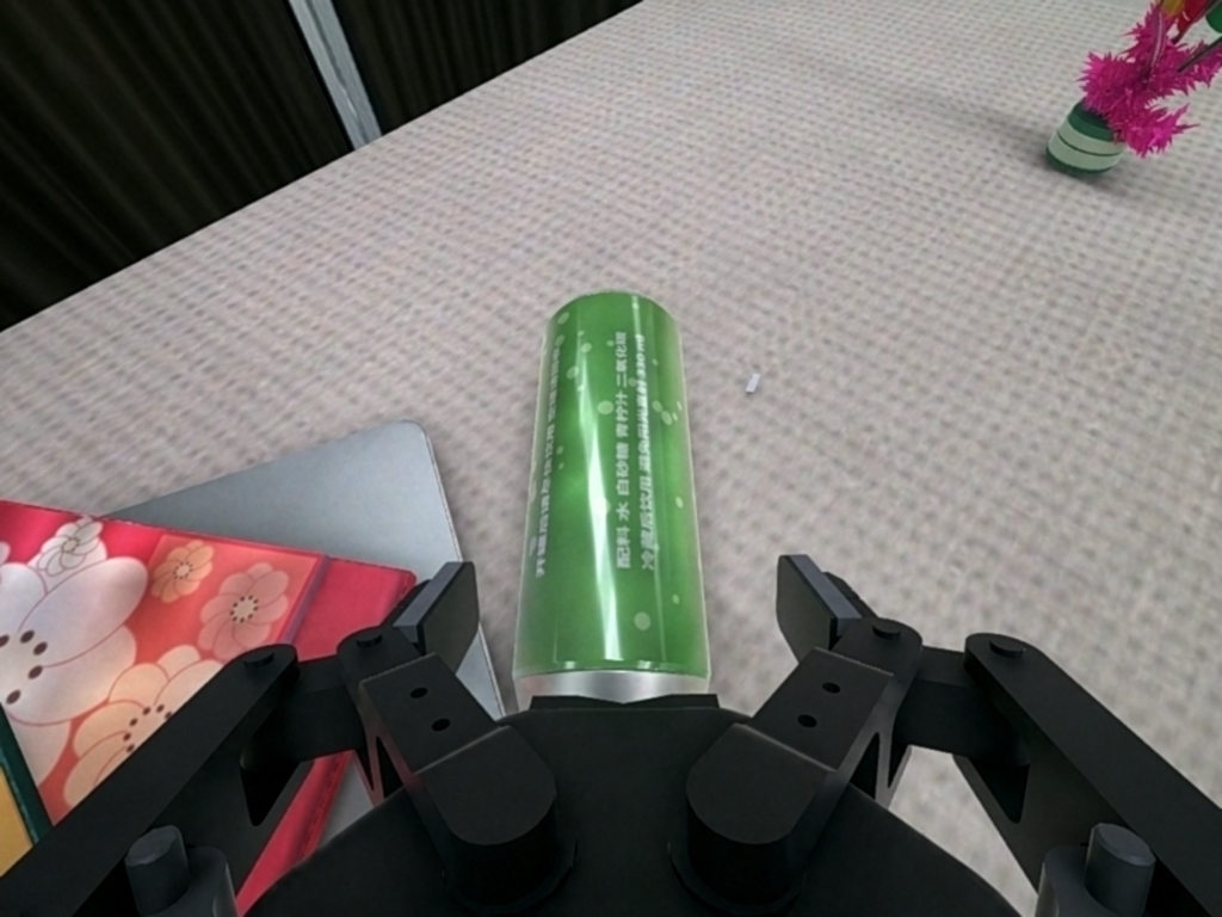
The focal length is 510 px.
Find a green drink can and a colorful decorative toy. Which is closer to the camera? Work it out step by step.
Green drink can: at (603, 445), depth ≈ 15.3 cm
Colorful decorative toy: at (1100, 125), depth ≈ 28.7 cm
Depths: 15.3 < 28.7
Answer: green drink can
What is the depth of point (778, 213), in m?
0.30
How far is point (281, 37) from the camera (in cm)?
66.2
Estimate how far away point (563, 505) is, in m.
0.15
